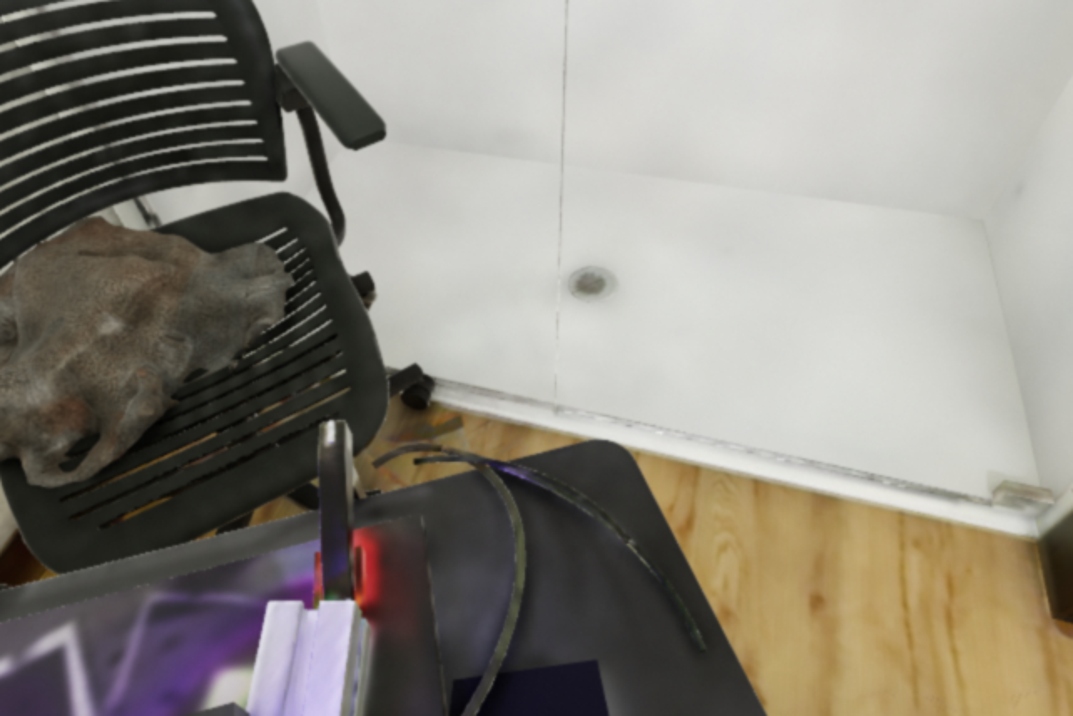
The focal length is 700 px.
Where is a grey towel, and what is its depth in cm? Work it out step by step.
Pixel: (167, 352)
Edges: (25, 473), (278, 260)
Size in pixels = √((278 − 25)² + (473 − 260)²) = 331 px
True size ≈ 36.6 cm
Depth = focal length × true size / size in pixels = 700 × 36.6 / 331 = 77.4 cm
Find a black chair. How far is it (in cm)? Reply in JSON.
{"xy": [196, 492], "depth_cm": 71.0}
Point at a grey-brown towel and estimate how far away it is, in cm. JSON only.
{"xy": [82, 333], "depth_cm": 73.3}
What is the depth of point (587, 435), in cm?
126.2
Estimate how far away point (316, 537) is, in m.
0.397
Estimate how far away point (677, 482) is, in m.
1.196
